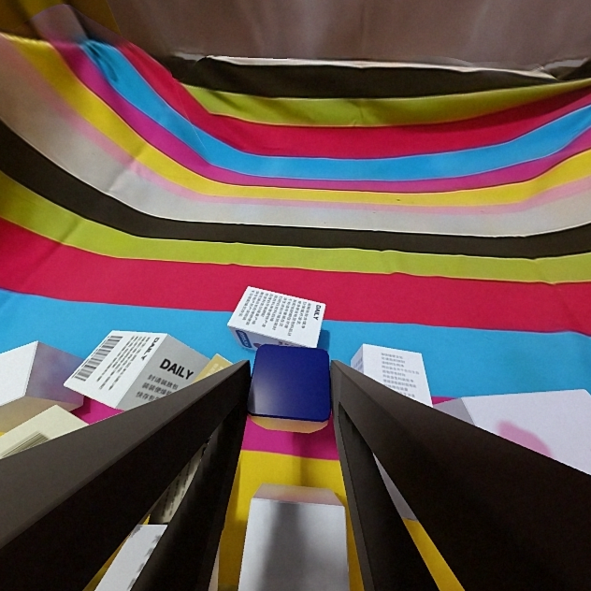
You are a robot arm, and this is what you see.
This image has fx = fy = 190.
Please determine how far apart the white box at pixel (254, 327) and the point at (334, 566) are.
approximately 0.118 metres
is the white box at pixel (254, 327) more distant from the lens than the dark blue block at pixel (300, 385)
yes
Of the point at (335, 422) and the point at (568, 461), which has the smaller depth?
the point at (335, 422)
